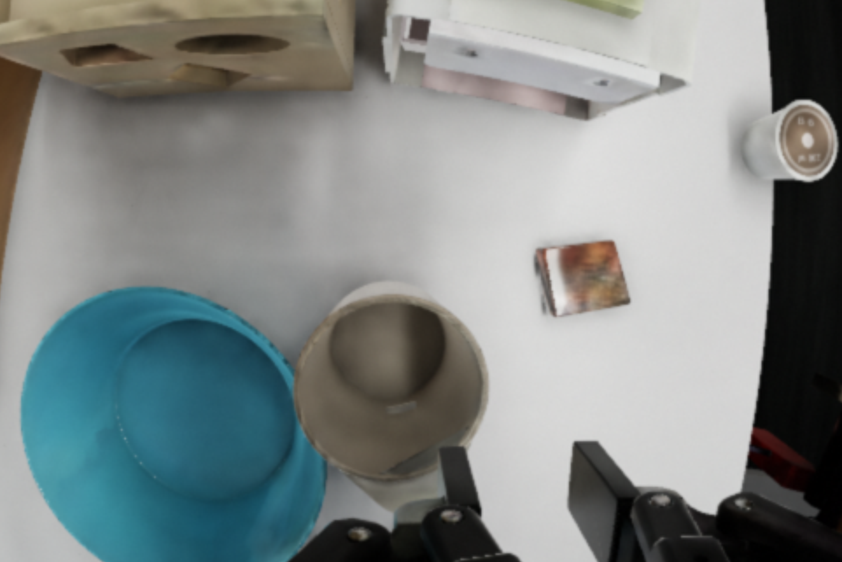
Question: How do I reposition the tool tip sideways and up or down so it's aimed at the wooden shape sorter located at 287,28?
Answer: 7.3 centimeters left, 14.0 centimeters up

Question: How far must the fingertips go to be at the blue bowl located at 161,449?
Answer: 27.4 centimeters

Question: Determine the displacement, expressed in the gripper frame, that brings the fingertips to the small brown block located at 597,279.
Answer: 8.0 centimeters right, 3.4 centimeters up, 17.7 centimeters forward

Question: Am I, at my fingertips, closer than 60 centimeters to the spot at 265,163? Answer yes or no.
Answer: yes

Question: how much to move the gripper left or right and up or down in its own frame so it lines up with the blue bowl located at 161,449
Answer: 18.2 centimeters left, 7.5 centimeters down

